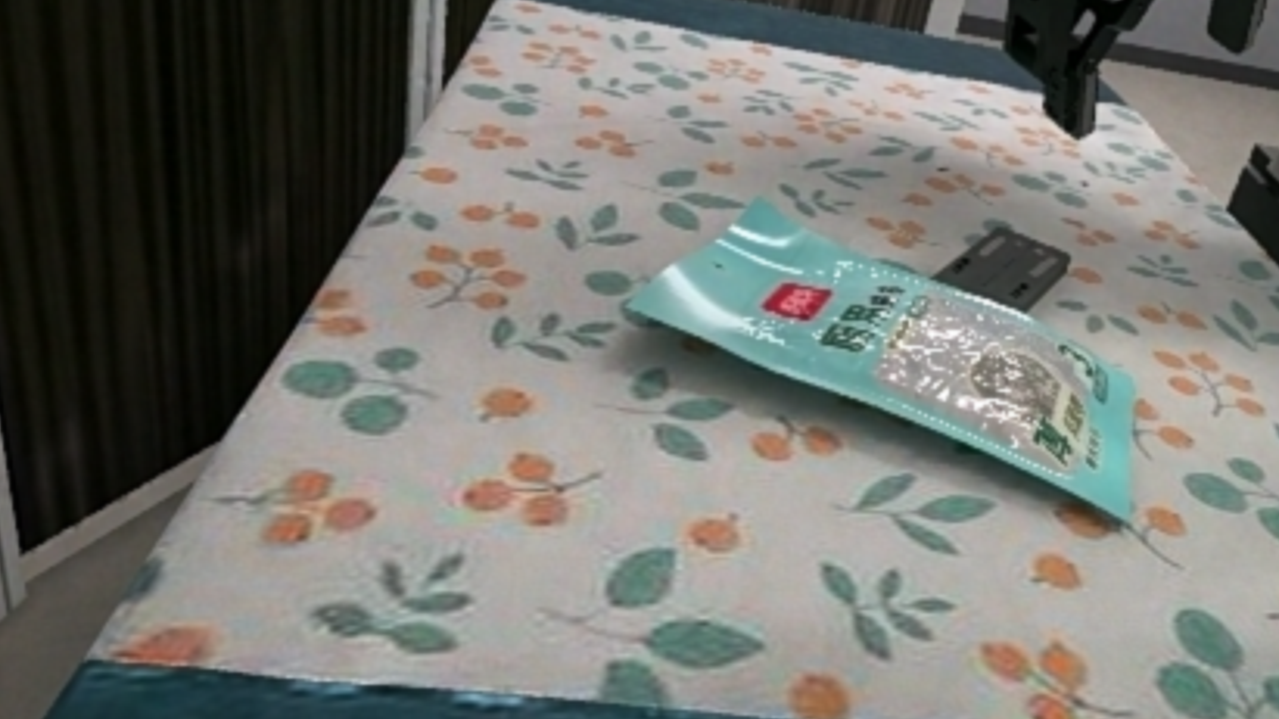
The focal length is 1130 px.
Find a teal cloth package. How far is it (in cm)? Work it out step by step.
Location: (857, 331)
Edges: (693, 252), (1128, 442)
Size in the image = sqrt((1128 - 693)**2 + (442 - 252)**2) = 475 px
Real size ~ 27.8 cm
Distance from the camera = focal length * real size / size in the image = 1130 * 27.8 / 475 = 66.1 cm
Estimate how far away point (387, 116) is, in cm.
153.3
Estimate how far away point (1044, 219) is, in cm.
92.8
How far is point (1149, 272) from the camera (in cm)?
87.5
